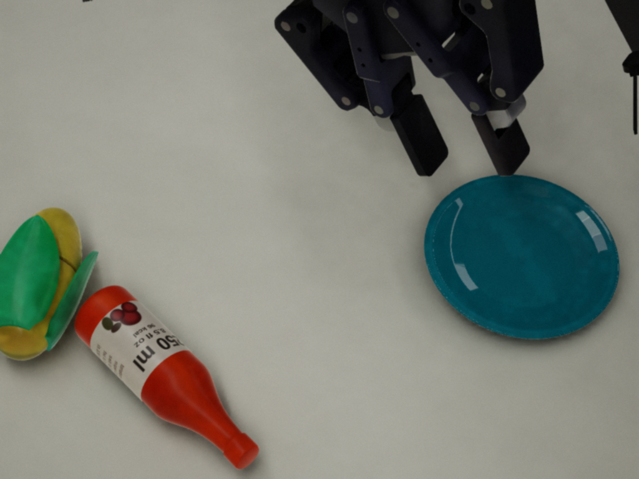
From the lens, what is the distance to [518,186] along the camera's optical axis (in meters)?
0.77

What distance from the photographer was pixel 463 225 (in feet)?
2.47

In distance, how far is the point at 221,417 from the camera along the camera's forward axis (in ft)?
2.17

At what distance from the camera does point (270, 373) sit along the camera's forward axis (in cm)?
70.4

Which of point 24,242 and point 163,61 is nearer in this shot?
point 24,242

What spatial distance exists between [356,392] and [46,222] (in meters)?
0.17

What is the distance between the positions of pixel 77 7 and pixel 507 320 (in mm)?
324

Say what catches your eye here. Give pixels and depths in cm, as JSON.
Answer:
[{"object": "teal plate", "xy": [500, 242], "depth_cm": 75.0}, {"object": "red bottle", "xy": [194, 388], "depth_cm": 66.3}]

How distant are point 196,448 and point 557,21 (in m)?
0.35

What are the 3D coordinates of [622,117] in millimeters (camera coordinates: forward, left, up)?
(817, -169, 68)

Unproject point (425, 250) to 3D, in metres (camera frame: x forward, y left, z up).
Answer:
(0.736, -0.053, -0.005)

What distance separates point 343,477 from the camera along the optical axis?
2.199 ft

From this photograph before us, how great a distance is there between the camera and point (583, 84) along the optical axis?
32.77 inches

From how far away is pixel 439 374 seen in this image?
0.71 metres

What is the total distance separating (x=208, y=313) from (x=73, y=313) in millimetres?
67

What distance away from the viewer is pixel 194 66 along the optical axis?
0.83 meters

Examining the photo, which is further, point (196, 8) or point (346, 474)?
point (196, 8)

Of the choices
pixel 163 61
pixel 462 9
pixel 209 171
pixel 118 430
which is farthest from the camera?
pixel 163 61
